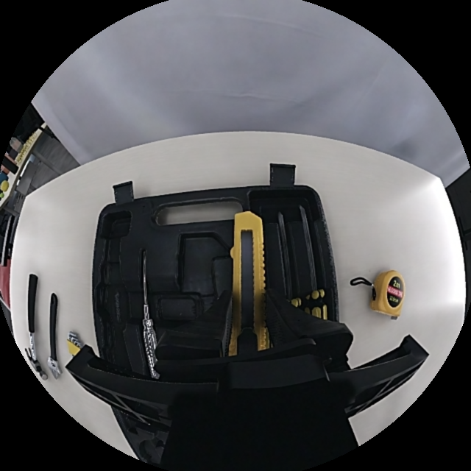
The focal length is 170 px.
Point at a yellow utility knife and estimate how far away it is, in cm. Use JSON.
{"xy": [253, 265], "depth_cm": 12.4}
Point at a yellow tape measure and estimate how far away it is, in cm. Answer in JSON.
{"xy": [383, 296], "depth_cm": 13.6}
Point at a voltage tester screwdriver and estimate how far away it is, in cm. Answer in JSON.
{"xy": [148, 342], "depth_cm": 12.5}
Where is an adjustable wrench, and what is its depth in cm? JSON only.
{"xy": [56, 301], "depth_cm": 14.6}
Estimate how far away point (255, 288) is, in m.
0.115
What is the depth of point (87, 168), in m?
0.222
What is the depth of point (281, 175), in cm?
16.7
